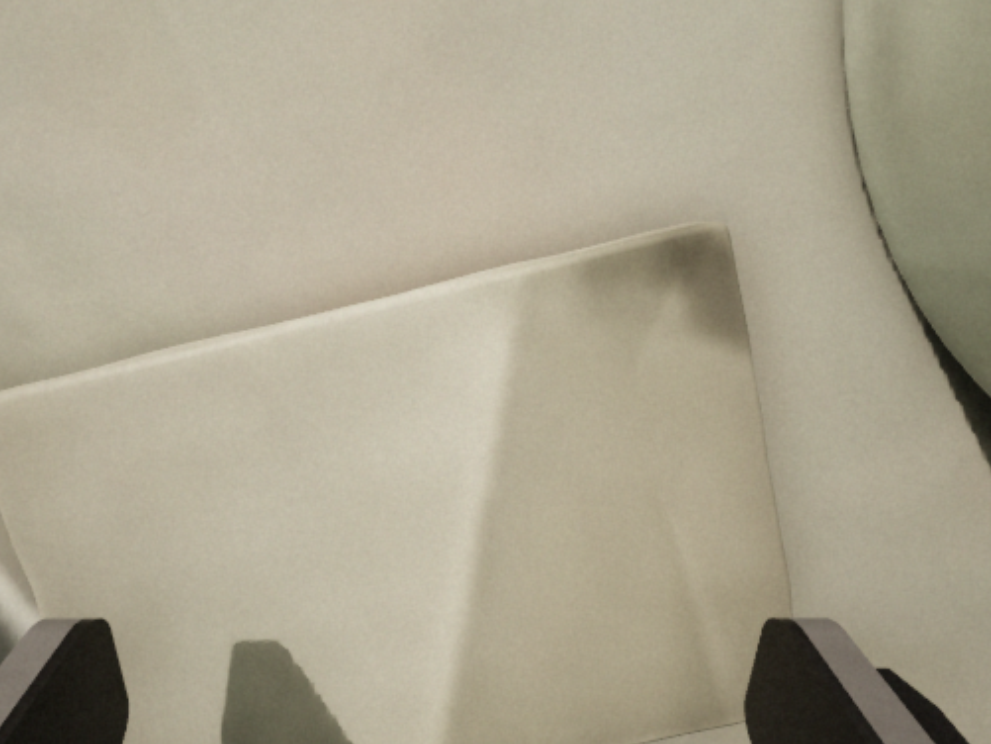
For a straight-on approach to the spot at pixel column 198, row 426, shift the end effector 3.9 cm left and 2.1 cm up.
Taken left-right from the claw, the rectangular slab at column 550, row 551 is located 1.9 cm right.
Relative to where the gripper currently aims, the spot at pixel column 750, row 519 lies 5.3 cm right and 0.5 cm up.
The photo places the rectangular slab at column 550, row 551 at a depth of 9.9 cm.
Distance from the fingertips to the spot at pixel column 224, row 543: 3.9 cm.
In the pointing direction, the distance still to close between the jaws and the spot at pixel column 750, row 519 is 1.8 cm.
